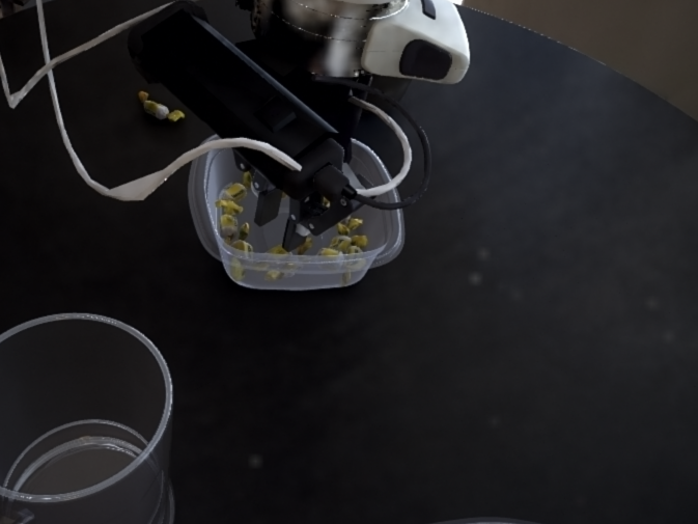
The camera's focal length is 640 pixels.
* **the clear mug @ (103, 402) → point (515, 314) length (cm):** 36
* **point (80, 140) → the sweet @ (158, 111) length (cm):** 8
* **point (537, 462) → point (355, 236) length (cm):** 24
